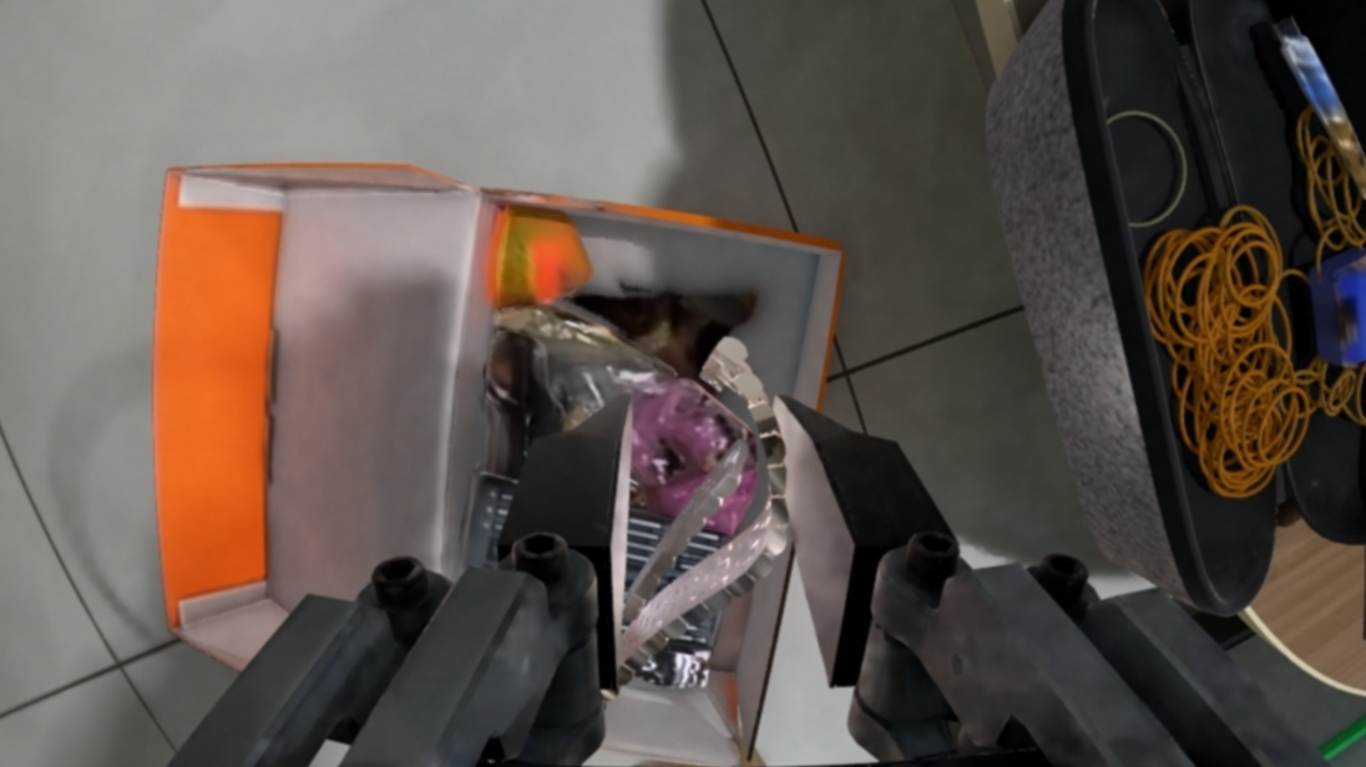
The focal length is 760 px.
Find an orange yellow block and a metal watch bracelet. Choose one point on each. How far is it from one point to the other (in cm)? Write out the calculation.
Orange yellow block: pixel (547, 242), depth ≈ 36.7 cm
Metal watch bracelet: pixel (759, 549), depth ≈ 12.7 cm
Offset across the image ≈ 15.7 cm
Depth offset = 36.7 − 12.7 = 24.0 cm
Straight-line distance = √(offset across the image² + depth offset²) = √(15.7² + 24.0²) = 28.7 cm
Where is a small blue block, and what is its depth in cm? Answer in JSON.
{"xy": [1346, 301], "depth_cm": 13.9}
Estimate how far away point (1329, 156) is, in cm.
13.1
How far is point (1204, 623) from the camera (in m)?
0.433
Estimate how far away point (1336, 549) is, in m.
0.192
